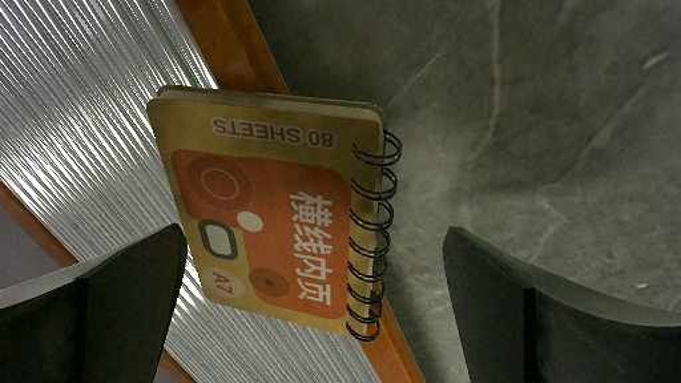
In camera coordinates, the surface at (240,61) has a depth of 12.2 cm.
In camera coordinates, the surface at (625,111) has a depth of 12.1 cm.
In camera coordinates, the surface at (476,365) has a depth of 12.1 cm.
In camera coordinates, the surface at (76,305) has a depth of 9.2 cm.
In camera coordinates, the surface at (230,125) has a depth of 12.5 cm.
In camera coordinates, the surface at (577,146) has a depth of 13.2 cm.
